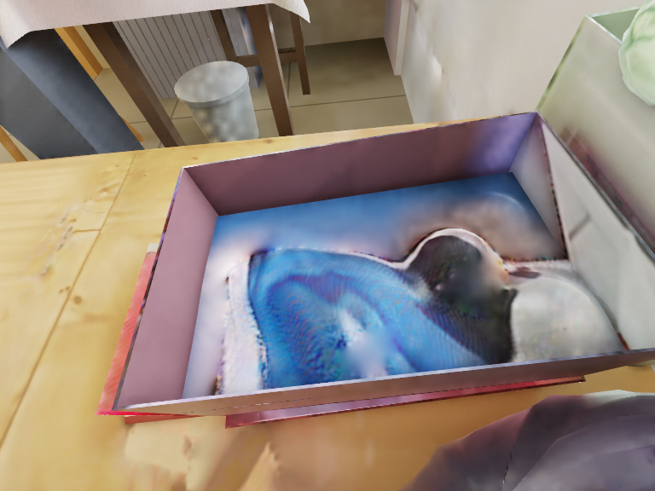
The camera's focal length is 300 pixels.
* **the dark red storage box @ (444, 151) camera distance:** 26.8 centimeters.
* **distance from camera to the bucket @ (206, 102):** 102.6 centimeters.
* **the surface at (611, 65) depth from viewpoint:** 20.8 centimeters.
